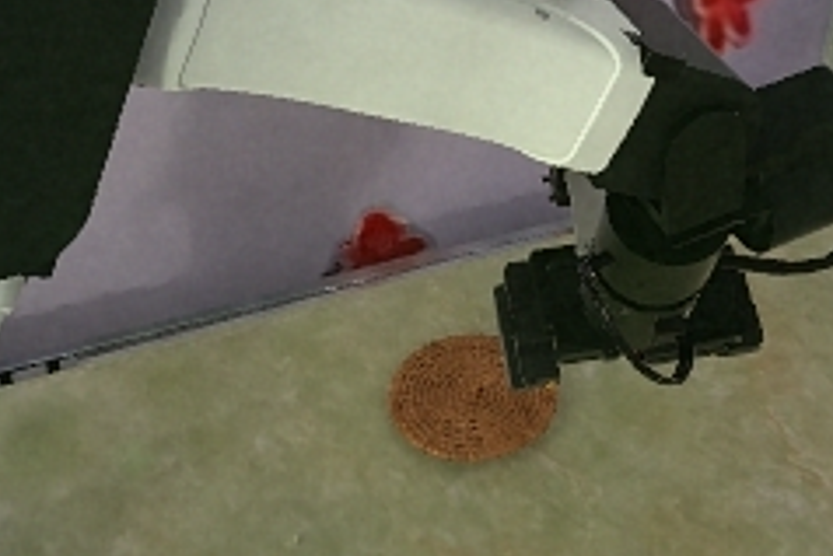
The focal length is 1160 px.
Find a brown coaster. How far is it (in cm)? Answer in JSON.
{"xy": [491, 421], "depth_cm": 72.7}
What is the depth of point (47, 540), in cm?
65.6
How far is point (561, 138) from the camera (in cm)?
42.1
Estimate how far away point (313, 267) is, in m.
0.885
